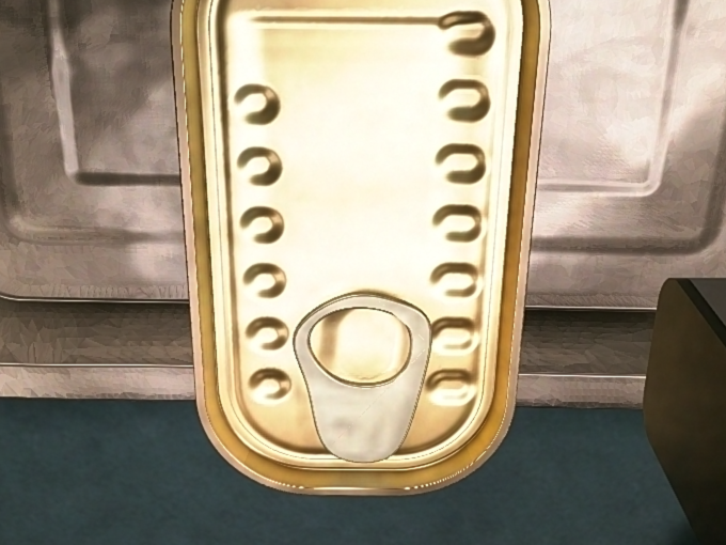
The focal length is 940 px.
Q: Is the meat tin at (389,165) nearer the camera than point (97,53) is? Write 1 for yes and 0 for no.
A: 1
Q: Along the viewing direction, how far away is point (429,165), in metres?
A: About 0.146 m.
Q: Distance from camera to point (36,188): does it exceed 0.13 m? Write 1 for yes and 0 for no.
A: 1
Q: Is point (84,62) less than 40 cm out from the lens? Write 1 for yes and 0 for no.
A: 1
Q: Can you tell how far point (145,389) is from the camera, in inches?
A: 9.6 in from the camera.
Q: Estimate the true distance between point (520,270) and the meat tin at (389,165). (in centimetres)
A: Looks like 2.7 cm.
